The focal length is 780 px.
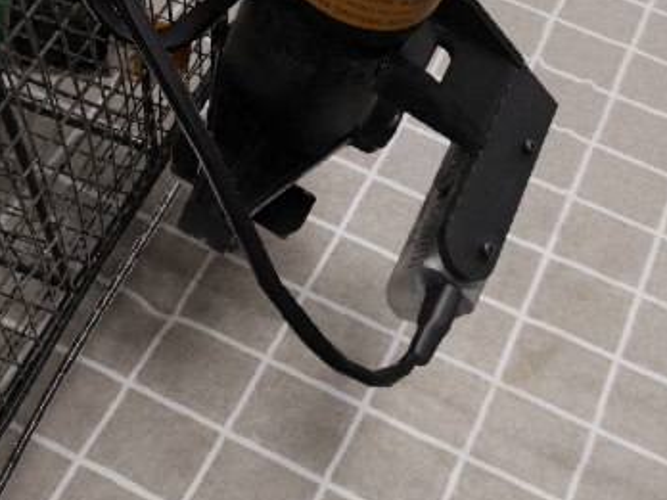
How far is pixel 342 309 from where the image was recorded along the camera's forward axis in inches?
14.19

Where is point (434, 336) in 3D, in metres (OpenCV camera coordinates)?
(0.030, 0.027, 0.236)

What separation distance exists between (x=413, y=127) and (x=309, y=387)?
16.1 cm

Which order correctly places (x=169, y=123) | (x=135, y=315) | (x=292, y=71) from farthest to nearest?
1. (x=169, y=123)
2. (x=135, y=315)
3. (x=292, y=71)

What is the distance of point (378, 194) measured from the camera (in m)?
0.401

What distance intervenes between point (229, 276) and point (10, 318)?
0.327ft

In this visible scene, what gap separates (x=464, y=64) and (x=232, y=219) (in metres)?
0.130

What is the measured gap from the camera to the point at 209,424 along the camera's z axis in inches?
12.71

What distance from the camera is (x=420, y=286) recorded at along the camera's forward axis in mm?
249

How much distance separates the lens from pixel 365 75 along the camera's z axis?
10.21 inches

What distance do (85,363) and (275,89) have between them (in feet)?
0.489

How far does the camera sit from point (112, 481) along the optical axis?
0.304m

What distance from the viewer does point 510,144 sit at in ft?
0.894

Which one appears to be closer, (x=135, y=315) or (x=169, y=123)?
(x=135, y=315)

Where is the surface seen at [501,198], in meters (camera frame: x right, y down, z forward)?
(0.054, -0.016, 0.264)

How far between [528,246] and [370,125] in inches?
5.55

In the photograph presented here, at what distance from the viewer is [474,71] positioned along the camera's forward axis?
10.83 inches

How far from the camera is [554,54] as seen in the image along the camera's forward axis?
470 millimetres

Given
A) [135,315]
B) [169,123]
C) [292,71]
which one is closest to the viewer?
[292,71]

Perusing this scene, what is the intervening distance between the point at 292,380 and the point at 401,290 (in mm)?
104

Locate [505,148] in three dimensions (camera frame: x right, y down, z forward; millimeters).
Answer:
(56, -32, 270)
